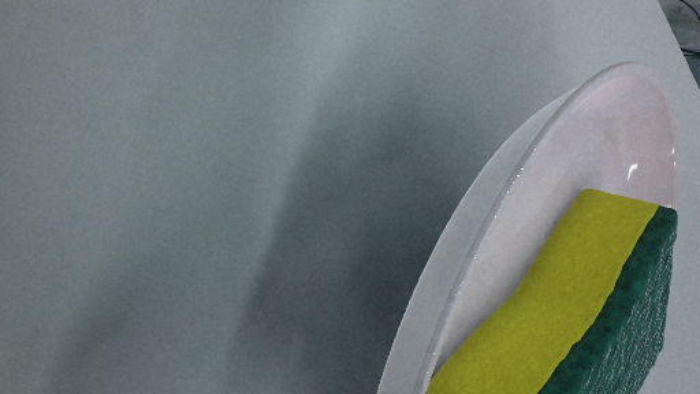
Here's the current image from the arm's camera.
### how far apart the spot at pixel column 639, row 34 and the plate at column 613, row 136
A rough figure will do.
around 16 cm

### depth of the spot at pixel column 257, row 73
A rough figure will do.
around 16 cm

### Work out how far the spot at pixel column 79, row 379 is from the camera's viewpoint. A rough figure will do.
around 14 cm

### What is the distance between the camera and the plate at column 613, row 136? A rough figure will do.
around 21 cm

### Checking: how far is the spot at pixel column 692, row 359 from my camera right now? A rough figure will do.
around 67 cm

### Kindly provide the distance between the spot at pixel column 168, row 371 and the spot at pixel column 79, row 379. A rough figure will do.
around 2 cm

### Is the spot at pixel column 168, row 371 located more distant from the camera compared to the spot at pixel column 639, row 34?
no

